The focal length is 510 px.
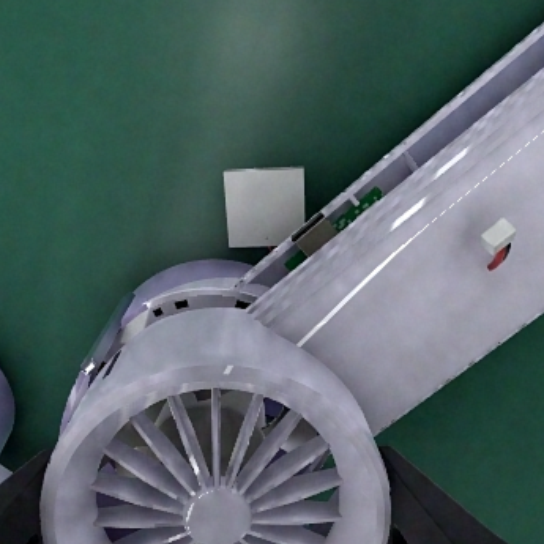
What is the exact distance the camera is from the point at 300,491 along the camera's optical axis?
0.098m

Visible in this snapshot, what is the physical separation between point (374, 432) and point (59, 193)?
0.099 metres

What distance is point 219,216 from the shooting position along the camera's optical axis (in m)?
0.137

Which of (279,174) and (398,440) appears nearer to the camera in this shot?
(279,174)

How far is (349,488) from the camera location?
0.326 feet

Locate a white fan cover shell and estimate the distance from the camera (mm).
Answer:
(399, 275), 99 mm

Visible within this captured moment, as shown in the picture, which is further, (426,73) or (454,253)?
(426,73)

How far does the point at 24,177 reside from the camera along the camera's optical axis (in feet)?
0.439

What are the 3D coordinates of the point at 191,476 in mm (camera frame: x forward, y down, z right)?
(96, 38, -15)

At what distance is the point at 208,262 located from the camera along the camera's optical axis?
0.449ft

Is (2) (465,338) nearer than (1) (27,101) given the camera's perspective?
Yes

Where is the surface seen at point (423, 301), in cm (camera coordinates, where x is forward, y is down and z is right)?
(10.0, 0.6, 2.9)

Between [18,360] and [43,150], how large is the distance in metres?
0.067

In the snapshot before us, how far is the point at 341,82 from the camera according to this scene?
0.405 feet

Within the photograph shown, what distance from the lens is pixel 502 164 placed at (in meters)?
0.095

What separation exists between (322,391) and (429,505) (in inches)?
0.92

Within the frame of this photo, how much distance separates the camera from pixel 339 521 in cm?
10.3

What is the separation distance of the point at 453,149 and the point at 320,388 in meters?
0.053
